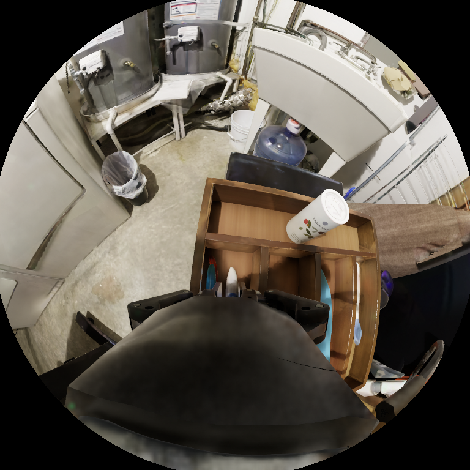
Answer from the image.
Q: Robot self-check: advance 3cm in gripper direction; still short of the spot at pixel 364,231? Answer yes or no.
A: Yes
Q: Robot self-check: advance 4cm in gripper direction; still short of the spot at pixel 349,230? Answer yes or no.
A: Yes
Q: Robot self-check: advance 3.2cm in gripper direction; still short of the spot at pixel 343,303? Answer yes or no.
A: No
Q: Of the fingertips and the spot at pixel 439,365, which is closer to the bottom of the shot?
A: The spot at pixel 439,365
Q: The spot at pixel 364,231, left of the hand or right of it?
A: Right
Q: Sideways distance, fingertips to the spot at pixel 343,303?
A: 16.3cm right
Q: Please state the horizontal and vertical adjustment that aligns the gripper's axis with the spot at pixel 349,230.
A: 21.6cm right / 7.5cm up
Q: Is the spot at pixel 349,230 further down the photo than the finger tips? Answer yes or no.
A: No
